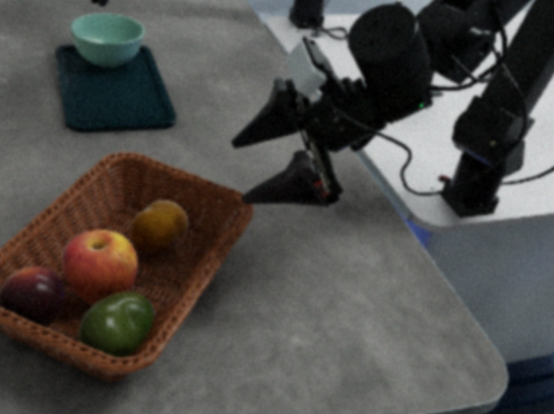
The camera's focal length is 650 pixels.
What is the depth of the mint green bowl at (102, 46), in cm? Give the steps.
Actual size ≈ 10.8 cm
Edges: (74, 40), (142, 40)
Size in pixels = 142 - 74 = 68 px
Depth = focal length × actual size / size in pixels = 650 × 10.8 / 68 = 103.2 cm
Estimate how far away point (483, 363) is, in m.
0.69
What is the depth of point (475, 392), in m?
0.65
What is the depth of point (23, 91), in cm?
100.6
